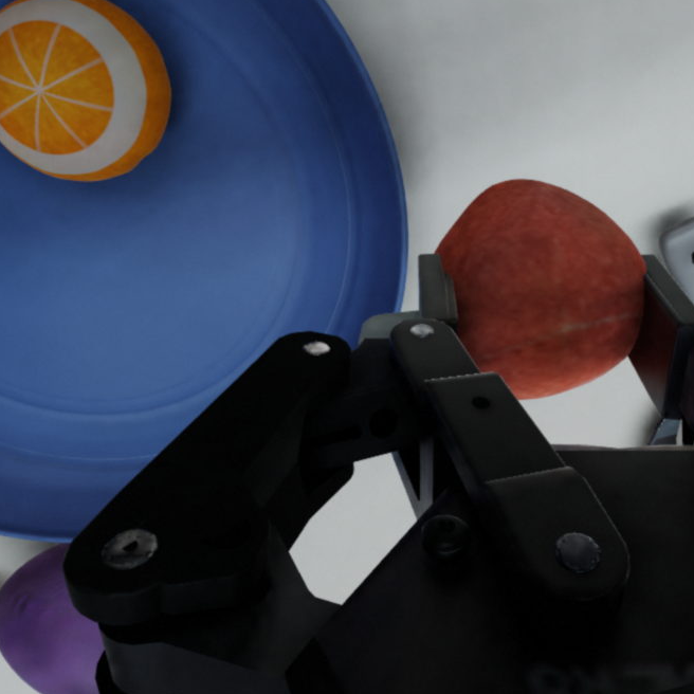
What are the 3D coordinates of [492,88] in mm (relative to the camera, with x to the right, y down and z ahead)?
(52, -93, 245)

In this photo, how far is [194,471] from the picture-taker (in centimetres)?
9.5

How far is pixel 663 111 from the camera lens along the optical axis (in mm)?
245

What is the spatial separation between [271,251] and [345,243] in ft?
0.095

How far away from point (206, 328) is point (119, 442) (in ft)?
0.220

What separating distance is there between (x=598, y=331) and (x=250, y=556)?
91 mm

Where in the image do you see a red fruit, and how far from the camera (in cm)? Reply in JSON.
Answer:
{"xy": [580, 309], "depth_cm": 14.0}

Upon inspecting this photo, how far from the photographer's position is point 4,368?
301 mm

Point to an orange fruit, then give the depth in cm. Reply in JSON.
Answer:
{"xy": [75, 87], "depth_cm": 21.0}

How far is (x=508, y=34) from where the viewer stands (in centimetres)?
23.7

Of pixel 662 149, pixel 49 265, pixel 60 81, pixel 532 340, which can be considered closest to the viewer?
pixel 532 340

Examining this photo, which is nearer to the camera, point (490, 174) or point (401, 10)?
point (401, 10)

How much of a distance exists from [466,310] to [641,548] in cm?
7.2

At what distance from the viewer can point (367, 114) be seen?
22.6cm

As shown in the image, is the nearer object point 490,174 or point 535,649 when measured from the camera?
point 535,649

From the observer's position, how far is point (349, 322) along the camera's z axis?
27.5 centimetres

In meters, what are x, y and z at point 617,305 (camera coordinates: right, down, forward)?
(0.057, -0.009, 0.143)

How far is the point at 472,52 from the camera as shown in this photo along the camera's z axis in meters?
0.240

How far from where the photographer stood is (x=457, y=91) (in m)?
0.246
